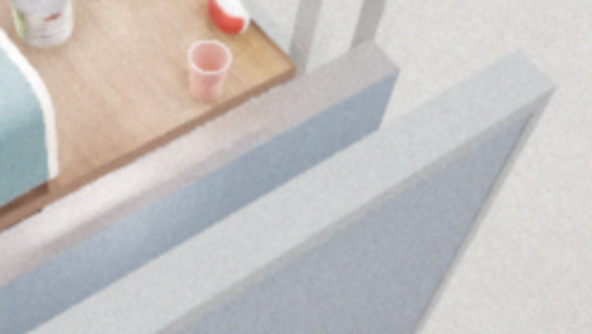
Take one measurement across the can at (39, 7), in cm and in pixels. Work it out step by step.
True size ≈ 6.1 cm
Edges: (12, 10), (71, 5)
Size in pixels = √((71 - 12)² + (10 - 5)²) = 59 px
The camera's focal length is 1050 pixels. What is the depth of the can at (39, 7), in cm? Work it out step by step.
Distance = focal length × true size / size in pixels = 1050 × 6.1 / 59 = 108.6 cm
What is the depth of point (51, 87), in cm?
108.0
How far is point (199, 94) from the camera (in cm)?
106.7
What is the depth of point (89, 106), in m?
1.067
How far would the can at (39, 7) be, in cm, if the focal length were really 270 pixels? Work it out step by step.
Distance = focal length × true size / size in pixels = 270 × 6.1 / 59 = 27.9 cm
